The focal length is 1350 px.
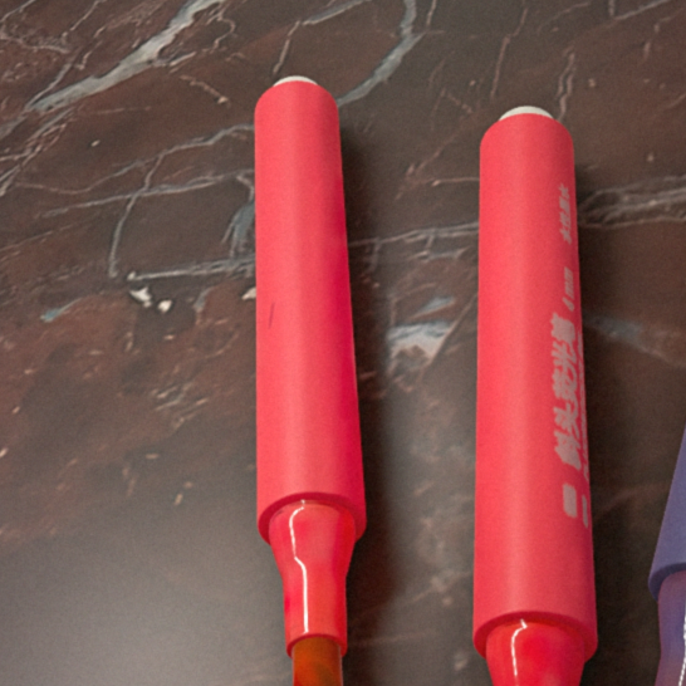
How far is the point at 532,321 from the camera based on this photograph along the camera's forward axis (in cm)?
18.8

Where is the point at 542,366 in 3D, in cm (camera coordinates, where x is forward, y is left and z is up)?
(18.3, -2.7, -0.3)

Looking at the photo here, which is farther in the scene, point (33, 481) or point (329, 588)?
point (33, 481)

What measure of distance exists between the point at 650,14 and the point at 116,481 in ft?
0.440

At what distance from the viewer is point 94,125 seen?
274 mm

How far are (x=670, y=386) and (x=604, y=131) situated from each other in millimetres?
60

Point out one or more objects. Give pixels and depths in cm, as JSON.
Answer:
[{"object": "red pen", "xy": [524, 200], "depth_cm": 20.5}]

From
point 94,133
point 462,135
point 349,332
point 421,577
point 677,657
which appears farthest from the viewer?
point 94,133

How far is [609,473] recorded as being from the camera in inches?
7.34

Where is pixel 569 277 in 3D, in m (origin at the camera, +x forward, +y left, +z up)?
(0.197, -0.033, 0.010)

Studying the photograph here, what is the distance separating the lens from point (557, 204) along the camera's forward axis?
20.6cm

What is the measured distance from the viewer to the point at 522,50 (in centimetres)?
25.7

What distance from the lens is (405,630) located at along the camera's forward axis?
17.7cm

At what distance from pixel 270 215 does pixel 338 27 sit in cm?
7.5

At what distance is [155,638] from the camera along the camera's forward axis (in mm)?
185

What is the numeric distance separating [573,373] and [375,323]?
4.2 cm

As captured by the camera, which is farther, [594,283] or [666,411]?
[594,283]

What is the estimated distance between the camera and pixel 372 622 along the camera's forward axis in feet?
0.587
